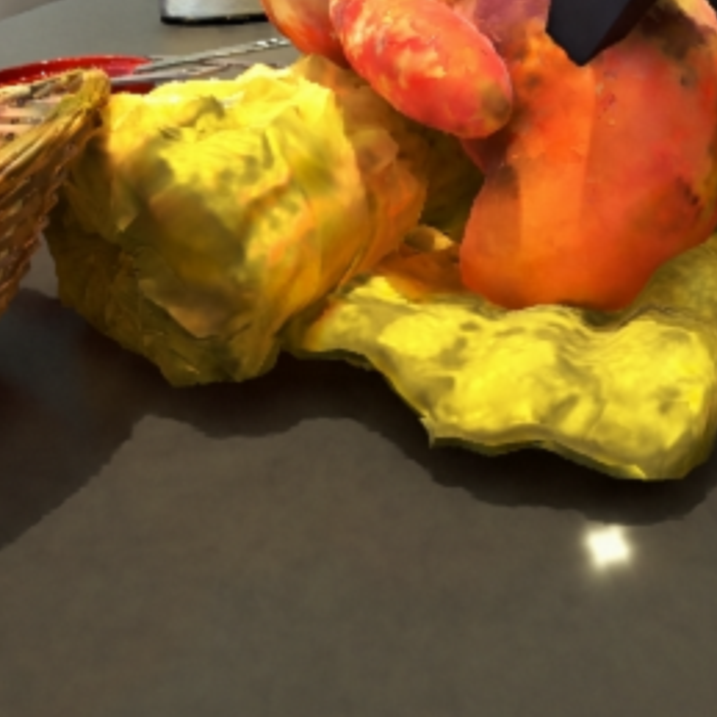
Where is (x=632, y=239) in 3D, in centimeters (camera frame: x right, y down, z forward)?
(6.2, -2.6, 17.2)

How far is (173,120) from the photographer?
17.3 centimetres

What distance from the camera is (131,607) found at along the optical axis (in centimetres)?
13.8

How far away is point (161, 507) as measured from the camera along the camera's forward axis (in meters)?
0.162

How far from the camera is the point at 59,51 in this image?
0.679m

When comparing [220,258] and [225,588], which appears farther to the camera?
[220,258]

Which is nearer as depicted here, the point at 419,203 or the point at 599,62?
the point at 599,62

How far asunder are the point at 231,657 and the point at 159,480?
0.051 metres

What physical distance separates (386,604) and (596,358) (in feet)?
0.209

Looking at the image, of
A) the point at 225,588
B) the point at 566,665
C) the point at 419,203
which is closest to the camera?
the point at 566,665

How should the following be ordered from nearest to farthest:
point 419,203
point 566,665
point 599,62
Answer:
point 566,665 < point 599,62 < point 419,203

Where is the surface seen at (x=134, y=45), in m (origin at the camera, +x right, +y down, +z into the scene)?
(-0.218, -0.276, 0.683)

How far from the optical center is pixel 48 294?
24.6 centimetres

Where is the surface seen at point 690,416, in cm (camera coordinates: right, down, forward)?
(6.1, 1.3, 14.1)

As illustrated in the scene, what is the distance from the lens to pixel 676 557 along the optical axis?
0.138m

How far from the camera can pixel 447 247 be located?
216mm

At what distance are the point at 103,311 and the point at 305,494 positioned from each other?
83mm

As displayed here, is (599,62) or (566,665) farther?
(599,62)

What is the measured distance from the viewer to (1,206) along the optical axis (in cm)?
14.7

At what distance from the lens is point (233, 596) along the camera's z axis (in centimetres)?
14.1

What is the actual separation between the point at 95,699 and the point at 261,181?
110mm

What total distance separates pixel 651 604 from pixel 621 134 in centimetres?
10.0

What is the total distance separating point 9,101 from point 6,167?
0.095 metres
